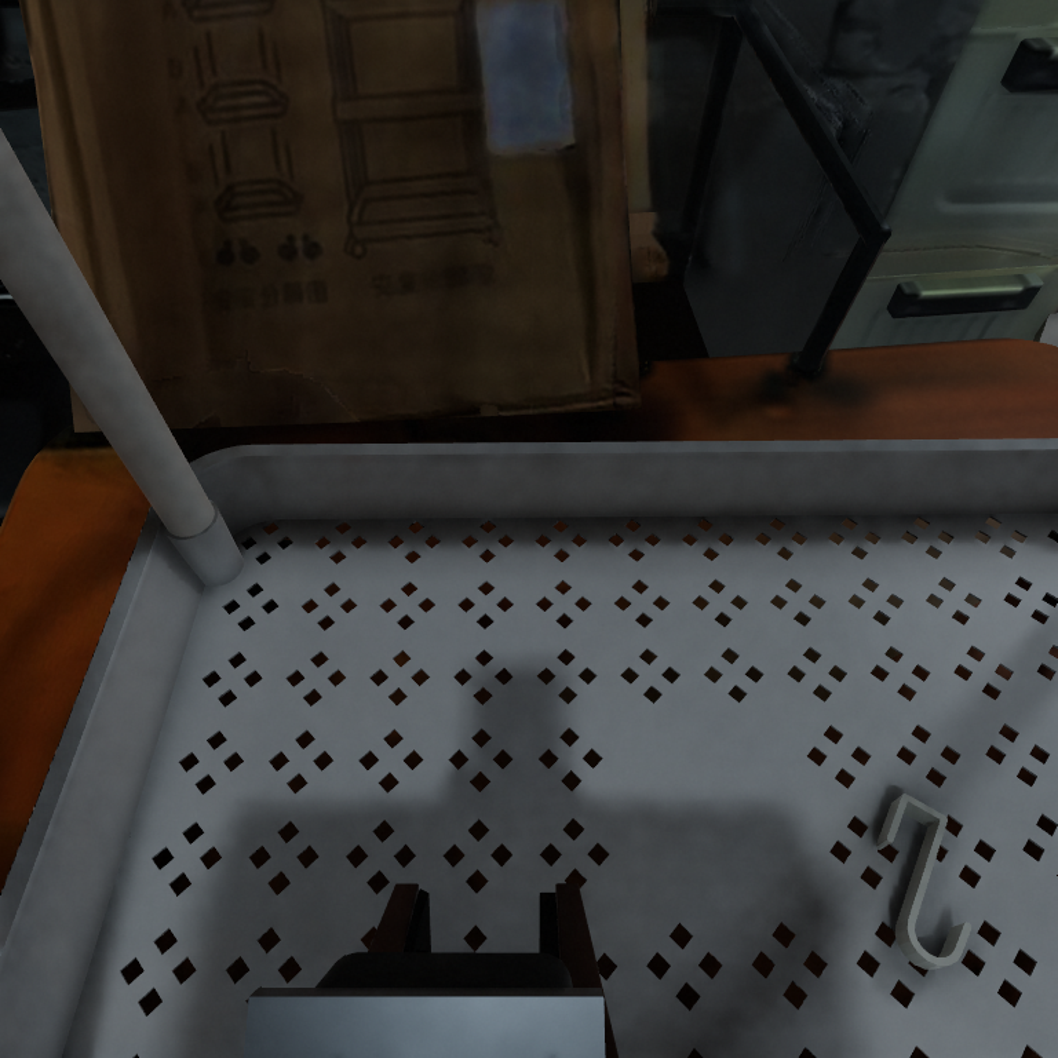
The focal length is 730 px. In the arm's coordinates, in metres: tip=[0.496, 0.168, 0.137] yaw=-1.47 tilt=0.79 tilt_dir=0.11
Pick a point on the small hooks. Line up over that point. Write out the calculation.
Small hooks: at (908, 918)
Where the gripper would land: (499, 986)
Gap right in the picture ≈ 0.107 m
Gap up in the picture ≈ 0.014 m
Picture right, in the arm's axes = (cos(yaw), sin(yaw)) = (cos(-1.47), sin(-1.47)) = (0.101, -0.995)
Picture up, in the arm's axes = (-sin(yaw), cos(yaw)) = (0.995, 0.101)
Move = gap right × picture right + gap up × picture up = 0.107 × (0.101, -0.995) + 0.014 × (0.995, 0.101) = (0.025, -0.105) m
New position = tip + move = (0.496, 0.168) + (0.025, -0.105) = (0.521, 0.063) m
Length of the move = √(0.025² + (-0.105)²) = 0.108 m
Lined up before moving (within 0.02 m)? 0.108 ≥ 0.02, so no
